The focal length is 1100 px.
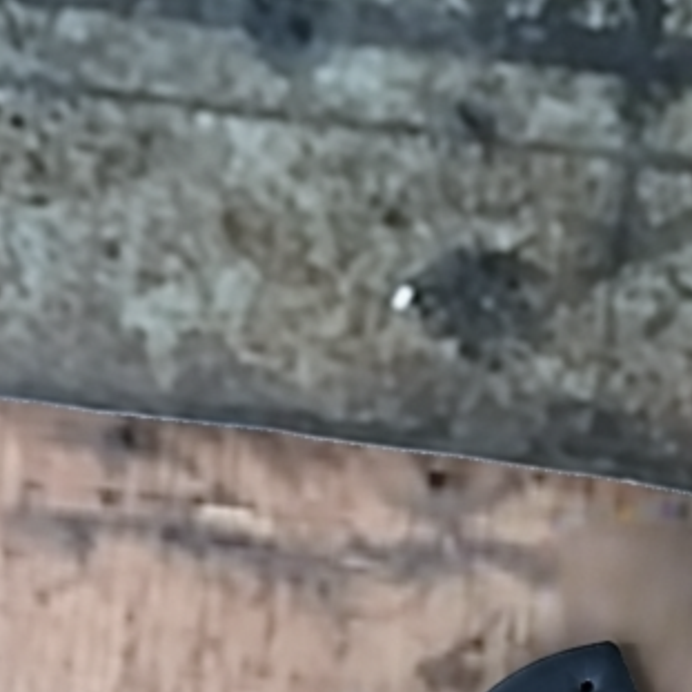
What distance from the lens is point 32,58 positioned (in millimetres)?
154

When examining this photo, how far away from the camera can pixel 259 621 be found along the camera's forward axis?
17.5 centimetres

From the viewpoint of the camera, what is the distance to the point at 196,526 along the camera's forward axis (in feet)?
0.57

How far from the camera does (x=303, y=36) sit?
0.15 m

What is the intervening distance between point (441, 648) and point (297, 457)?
0.04m

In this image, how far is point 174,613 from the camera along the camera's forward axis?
6.97 inches

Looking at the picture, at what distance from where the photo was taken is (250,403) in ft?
0.51

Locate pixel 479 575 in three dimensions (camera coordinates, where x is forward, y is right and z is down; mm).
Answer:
(168, 21, 36)

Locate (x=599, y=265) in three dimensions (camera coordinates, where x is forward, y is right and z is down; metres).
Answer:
(0.144, 0.034, -0.010)

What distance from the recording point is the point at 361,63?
0.15 m

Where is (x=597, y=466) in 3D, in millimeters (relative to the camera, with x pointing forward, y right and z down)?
(147, 34, 17)

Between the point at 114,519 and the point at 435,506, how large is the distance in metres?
0.05

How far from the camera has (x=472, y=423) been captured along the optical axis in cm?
15.0

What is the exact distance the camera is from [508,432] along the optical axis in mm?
149

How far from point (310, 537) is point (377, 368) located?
0.04m
